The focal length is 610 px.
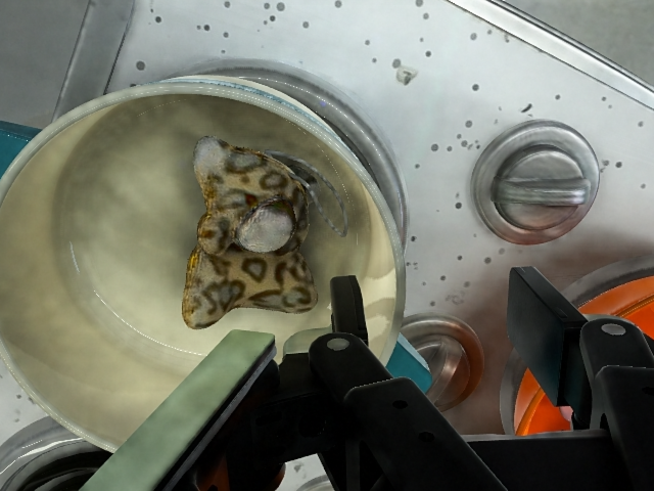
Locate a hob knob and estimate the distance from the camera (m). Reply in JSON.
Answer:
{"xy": [550, 180], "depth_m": 0.245}

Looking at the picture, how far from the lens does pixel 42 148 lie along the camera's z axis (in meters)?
0.165

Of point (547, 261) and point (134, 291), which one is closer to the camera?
point (134, 291)

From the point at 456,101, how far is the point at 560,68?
43 mm

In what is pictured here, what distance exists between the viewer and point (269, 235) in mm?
195

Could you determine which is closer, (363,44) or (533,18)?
(363,44)

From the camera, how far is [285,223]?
0.195m

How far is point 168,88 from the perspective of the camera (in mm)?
157

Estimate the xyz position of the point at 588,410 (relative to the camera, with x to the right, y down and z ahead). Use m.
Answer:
(0.055, 0.035, 0.129)

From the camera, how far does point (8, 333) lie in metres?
0.184

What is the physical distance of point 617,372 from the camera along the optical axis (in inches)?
4.07

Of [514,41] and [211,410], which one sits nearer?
[211,410]

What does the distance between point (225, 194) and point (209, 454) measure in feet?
0.380

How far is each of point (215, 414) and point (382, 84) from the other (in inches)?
6.74

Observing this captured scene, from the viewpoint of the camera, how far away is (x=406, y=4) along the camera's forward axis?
229 mm

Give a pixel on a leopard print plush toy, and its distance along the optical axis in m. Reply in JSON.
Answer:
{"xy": [273, 269], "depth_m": 0.217}

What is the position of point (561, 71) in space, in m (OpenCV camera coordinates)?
(0.093, -0.069, 0.242)

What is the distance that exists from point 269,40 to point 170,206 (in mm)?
73

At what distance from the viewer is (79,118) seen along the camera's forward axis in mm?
159
